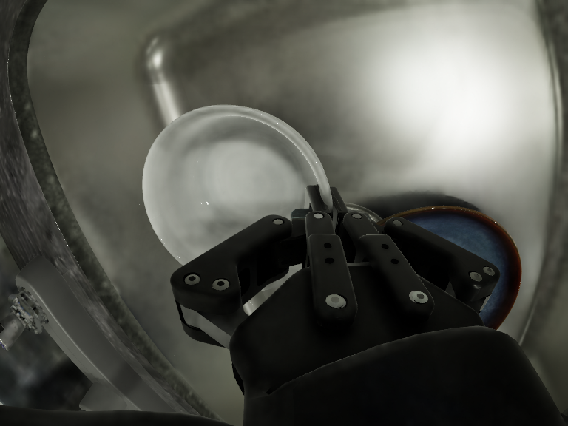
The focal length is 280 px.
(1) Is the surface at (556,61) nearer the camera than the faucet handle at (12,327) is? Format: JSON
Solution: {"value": false}
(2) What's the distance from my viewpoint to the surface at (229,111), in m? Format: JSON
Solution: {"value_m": 0.130}
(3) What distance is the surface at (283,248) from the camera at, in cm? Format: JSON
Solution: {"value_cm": 12.0}
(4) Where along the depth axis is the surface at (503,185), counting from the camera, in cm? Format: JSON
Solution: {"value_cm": 20.1}
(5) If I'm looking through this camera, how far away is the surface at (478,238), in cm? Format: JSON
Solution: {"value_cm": 21.6}
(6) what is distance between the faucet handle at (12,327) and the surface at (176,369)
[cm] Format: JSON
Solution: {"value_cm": 13.1}
